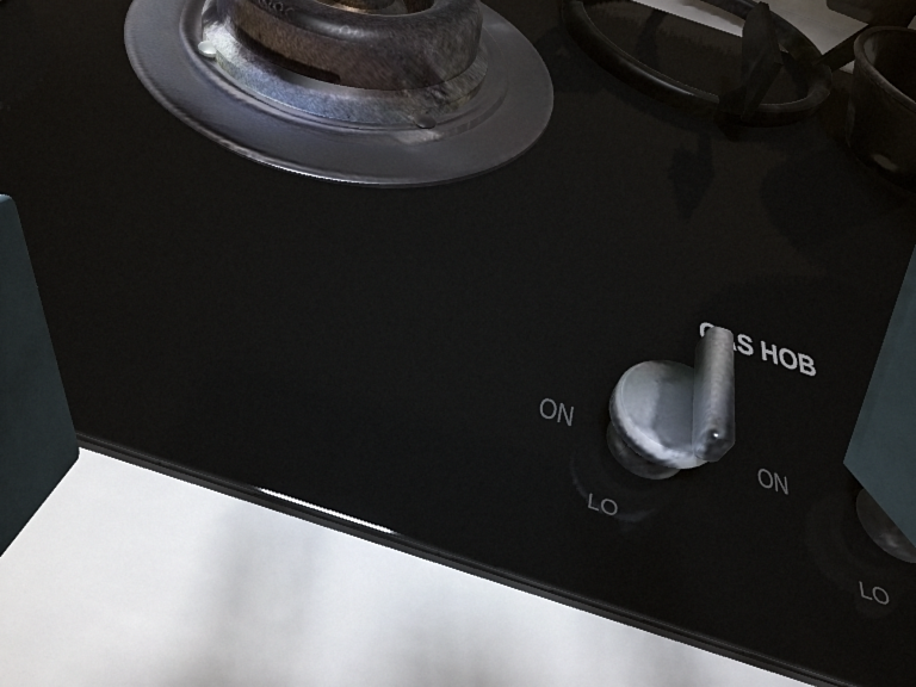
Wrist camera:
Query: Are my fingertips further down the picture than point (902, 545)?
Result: no
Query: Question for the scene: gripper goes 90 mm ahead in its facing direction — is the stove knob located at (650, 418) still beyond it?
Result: yes
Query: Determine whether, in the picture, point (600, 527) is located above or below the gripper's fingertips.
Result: below
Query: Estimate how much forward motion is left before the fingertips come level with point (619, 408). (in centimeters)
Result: roughly 11.5 cm
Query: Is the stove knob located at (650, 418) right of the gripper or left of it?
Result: right
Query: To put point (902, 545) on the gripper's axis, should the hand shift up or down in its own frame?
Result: down
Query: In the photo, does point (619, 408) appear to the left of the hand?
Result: no
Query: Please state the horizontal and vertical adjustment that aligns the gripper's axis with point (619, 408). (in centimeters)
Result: right by 4.9 cm and down by 7.9 cm
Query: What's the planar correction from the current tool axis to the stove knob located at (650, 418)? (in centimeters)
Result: right by 5.8 cm and down by 8.1 cm
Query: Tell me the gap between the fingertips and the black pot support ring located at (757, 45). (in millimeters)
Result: roughly 349 mm
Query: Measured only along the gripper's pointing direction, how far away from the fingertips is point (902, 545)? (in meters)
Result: roughly 0.102 m
